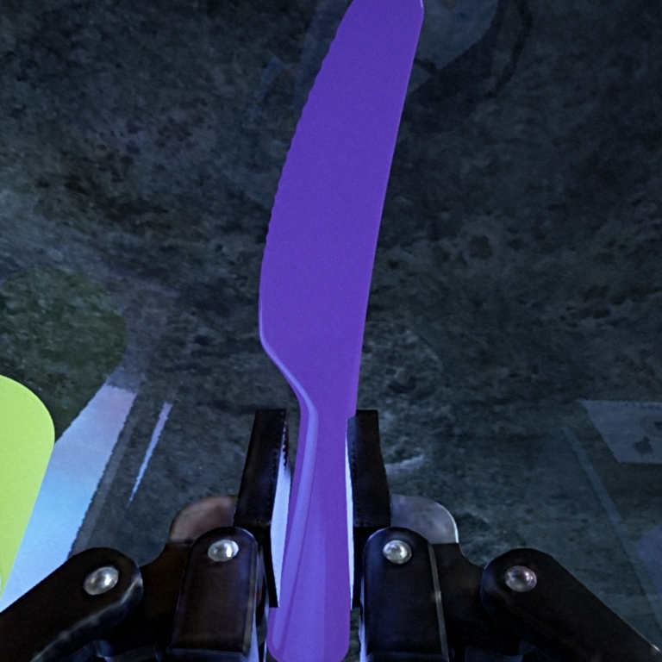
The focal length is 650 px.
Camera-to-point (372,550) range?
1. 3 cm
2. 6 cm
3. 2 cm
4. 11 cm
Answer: 4
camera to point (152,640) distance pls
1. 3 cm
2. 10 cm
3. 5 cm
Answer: 2
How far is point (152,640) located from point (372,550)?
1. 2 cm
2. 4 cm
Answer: 2
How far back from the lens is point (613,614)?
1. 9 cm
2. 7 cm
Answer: 1
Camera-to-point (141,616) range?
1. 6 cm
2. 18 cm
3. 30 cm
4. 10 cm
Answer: 4
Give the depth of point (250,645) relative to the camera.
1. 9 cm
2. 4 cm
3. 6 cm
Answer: 1
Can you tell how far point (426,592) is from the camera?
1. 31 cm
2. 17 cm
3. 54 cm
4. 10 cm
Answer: 4
